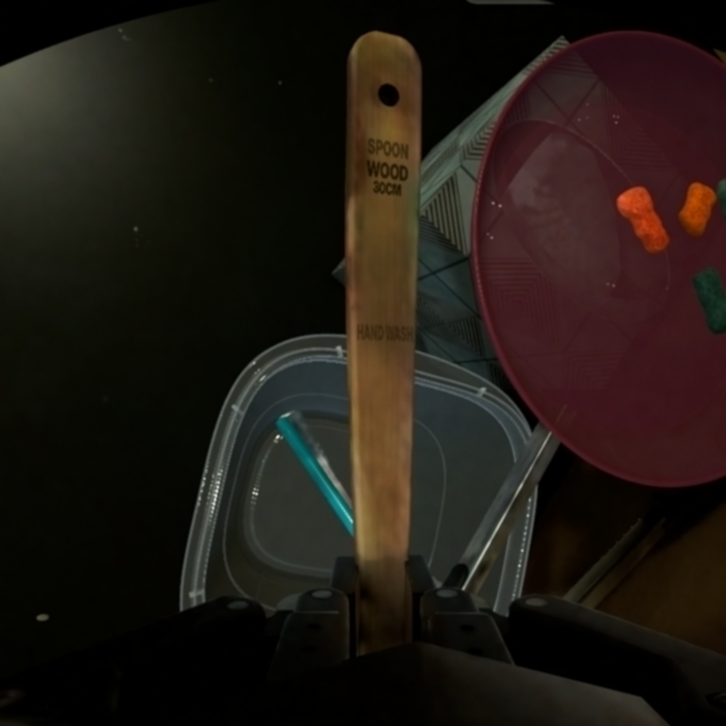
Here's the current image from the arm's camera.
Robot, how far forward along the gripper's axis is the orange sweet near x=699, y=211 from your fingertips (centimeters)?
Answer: Around 8.4 centimeters.
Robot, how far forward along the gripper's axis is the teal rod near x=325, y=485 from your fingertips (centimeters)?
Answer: Around 13.1 centimeters.
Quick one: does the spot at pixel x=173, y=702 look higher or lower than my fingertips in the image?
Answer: Lower.
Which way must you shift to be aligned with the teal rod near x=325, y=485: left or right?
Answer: Left.
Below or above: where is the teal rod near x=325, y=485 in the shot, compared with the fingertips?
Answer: Above.
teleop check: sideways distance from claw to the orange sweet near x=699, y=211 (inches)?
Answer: 5.8 inches to the right.
